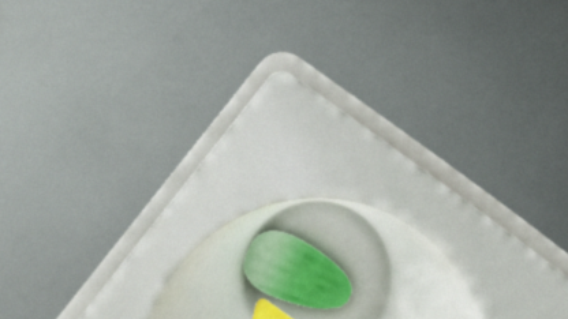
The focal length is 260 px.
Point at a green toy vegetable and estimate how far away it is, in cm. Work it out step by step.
Pixel: (287, 271)
Opposite edges: (248, 249), (349, 299)
Size in the image = √((349 - 248)² + (299 - 249)²) = 113 px
True size ≈ 7.1 cm
Distance from the camera = focal length · true size / size in the image = 260 · 7.1 / 113 = 16.3 cm
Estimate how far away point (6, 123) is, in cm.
20.6
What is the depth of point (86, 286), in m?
0.086
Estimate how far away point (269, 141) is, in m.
0.080
